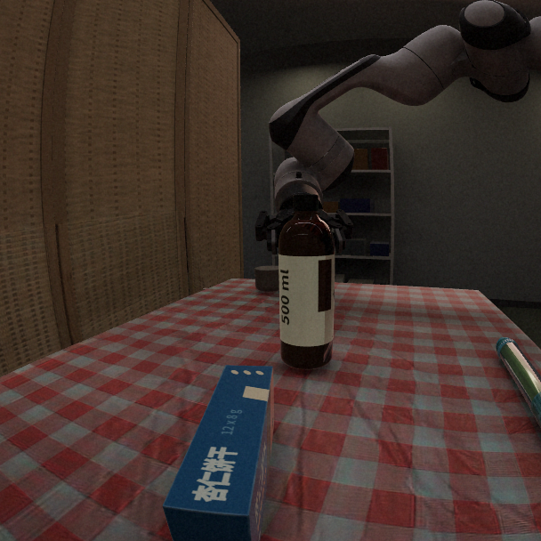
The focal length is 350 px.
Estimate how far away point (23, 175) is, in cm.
55.3
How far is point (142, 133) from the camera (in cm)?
76.5
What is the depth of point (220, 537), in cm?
13.6
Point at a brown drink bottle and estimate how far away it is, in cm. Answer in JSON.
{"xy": [301, 329], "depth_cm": 38.8}
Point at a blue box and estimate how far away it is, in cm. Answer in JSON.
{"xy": [206, 488], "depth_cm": 14.7}
